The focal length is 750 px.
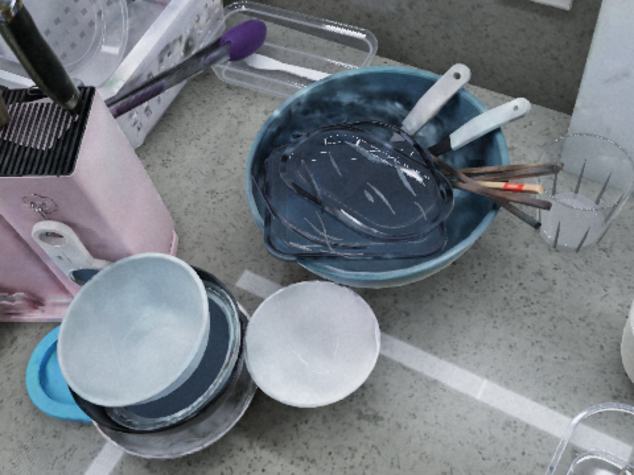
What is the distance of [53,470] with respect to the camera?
730 millimetres

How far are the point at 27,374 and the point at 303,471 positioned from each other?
302mm

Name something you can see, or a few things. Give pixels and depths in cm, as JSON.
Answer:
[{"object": "small light blue bowl", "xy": [110, 342], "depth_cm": 73.8}, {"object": "container lid", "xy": [371, 169], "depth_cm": 74.9}, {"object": "chopstick", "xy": [469, 189], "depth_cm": 70.6}, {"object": "white bowl", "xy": [295, 368], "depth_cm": 74.0}]

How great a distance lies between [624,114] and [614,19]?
0.339 feet

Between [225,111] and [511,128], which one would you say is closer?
[511,128]

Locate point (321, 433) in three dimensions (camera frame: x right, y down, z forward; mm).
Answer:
(4, 185, 713)

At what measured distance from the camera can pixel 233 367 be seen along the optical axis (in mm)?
682

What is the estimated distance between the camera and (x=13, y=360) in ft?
2.618

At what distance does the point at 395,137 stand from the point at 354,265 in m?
0.143

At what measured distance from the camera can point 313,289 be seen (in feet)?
2.408

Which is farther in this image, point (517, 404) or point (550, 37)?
point (550, 37)

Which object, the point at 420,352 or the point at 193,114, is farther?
the point at 193,114

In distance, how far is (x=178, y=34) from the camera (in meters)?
0.912

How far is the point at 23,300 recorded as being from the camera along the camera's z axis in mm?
812

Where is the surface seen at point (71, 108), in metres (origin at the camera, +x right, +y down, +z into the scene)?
(-0.209, -0.110, 0.646)

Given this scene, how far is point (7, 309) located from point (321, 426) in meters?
0.367

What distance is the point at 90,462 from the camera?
2.391 ft

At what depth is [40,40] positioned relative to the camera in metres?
0.580
